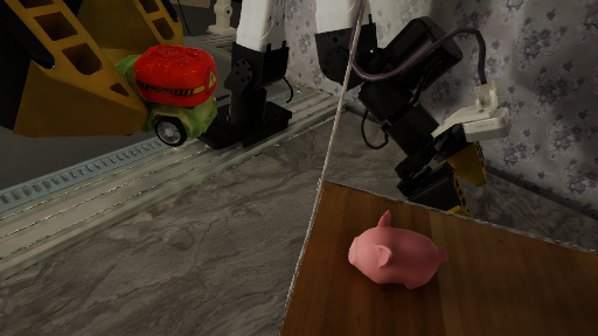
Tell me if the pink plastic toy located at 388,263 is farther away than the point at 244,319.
No.

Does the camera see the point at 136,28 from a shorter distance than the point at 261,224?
Yes.

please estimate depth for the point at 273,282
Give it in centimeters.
37

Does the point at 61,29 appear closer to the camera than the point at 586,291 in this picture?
Yes.

